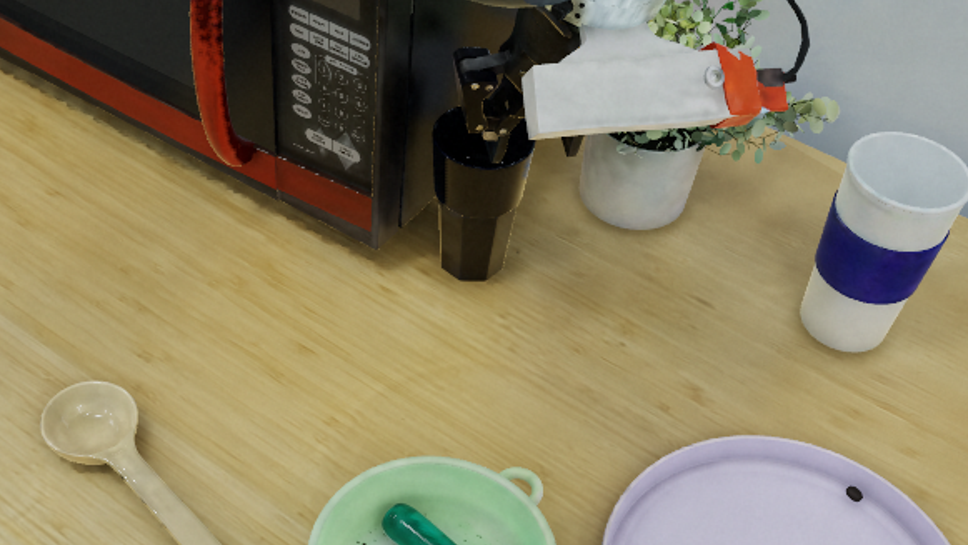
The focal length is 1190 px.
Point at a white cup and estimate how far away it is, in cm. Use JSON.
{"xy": [853, 289], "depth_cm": 88.4}
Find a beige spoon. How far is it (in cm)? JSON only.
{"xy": [72, 430], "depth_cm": 83.9}
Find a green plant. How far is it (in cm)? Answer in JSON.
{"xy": [623, 164], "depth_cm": 96.8}
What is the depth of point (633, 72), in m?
0.657
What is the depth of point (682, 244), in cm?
101.1
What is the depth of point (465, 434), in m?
0.863
